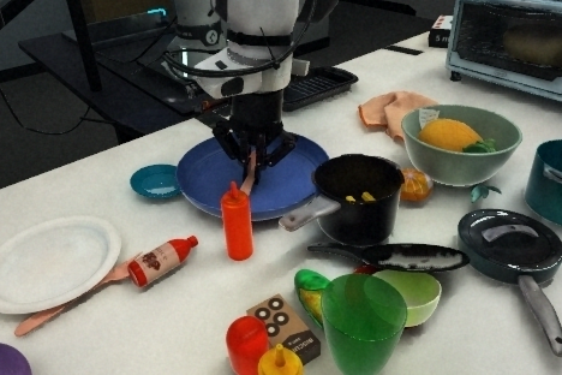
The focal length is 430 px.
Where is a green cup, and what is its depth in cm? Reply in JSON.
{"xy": [356, 325], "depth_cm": 44.4}
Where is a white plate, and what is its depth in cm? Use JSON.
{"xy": [63, 262], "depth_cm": 57.2}
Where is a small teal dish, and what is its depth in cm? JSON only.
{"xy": [154, 180], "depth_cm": 71.7}
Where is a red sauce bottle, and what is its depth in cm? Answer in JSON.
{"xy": [235, 209], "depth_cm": 51.2}
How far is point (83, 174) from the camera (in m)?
0.766
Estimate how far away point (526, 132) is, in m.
0.799
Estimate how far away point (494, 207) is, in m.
0.620
